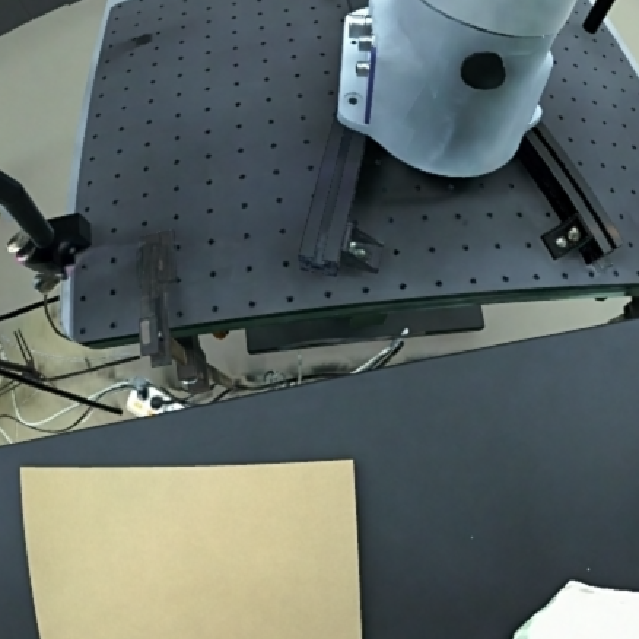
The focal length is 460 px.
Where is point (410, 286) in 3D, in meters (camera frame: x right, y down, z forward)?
(0.073, -0.027, 0.363)

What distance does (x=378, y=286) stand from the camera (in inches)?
14.31

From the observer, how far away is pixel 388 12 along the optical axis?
0.932 ft

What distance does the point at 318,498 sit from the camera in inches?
12.88

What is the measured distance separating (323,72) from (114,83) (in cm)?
22.6

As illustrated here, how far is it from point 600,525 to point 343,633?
0.239 m

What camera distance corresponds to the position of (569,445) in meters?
0.337

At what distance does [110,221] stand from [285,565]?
33.2cm

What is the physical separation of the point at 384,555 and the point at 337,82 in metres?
0.433

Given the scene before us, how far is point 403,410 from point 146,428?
20.7 cm

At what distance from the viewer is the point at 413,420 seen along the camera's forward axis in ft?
1.133

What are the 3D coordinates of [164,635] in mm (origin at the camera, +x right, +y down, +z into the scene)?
(-130, 256, 300)

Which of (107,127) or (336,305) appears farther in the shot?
(107,127)

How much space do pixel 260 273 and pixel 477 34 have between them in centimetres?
23.9

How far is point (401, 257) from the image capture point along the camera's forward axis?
1.215ft

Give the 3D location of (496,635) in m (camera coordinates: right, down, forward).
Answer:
(0.151, 0.256, 0.296)

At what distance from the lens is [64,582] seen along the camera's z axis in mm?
309

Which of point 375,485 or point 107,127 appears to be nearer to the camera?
point 375,485

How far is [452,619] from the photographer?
0.302 m

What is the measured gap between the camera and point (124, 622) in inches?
11.87

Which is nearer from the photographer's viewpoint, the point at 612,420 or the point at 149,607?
the point at 149,607
